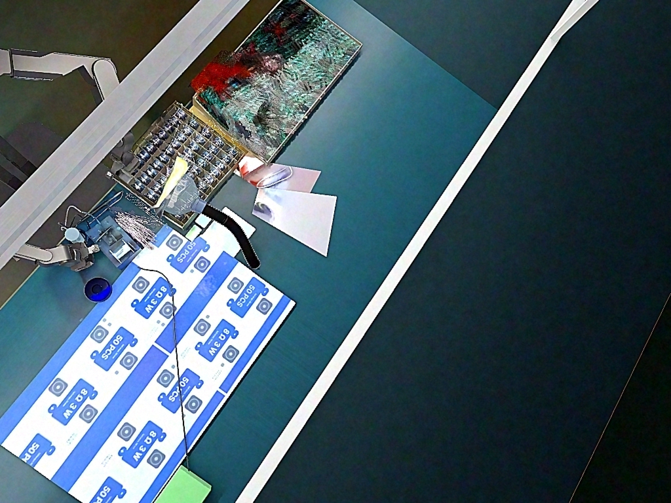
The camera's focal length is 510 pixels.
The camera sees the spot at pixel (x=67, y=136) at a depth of 3.0 metres.
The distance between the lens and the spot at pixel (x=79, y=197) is 2.7 metres.
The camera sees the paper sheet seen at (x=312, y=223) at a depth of 2.4 metres.
